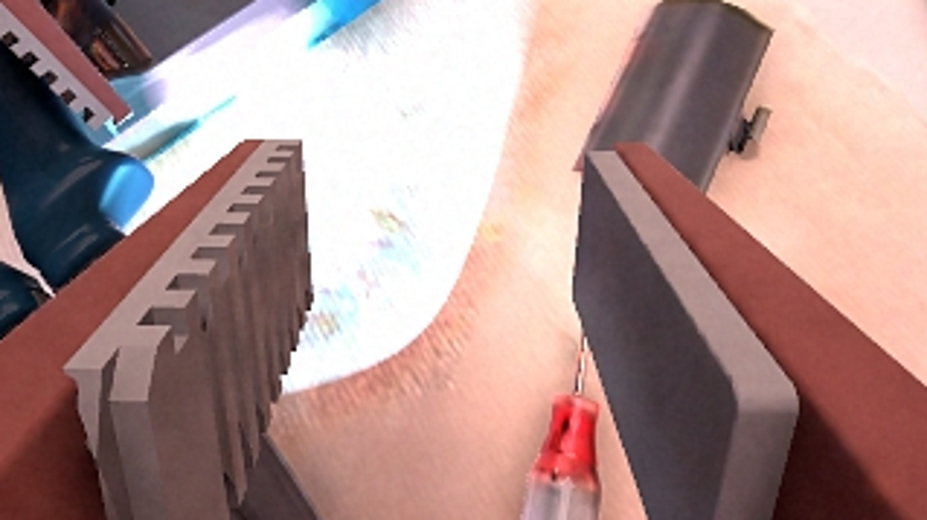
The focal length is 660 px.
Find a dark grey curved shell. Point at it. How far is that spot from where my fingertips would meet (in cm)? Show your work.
Where the fingertips would meet: pixel (442, 224), depth: about 7.4 cm
Dark grey curved shell: pixel (678, 47), depth: about 20.1 cm
Ahead = object depth - fingertip depth = 20.1 - 7.4 = 12.7 cm
Right of the fingertips: about 7.6 cm
Down from the fingertips: about -4.7 cm
Distance = sqrt(ahead^2 + right^2 + down^2) = sqrt(12.7^2 + 7.6^2 + (-4.7)^2) = 15.5 cm
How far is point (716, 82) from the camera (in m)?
0.19
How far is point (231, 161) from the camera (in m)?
0.07
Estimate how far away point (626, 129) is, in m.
0.19
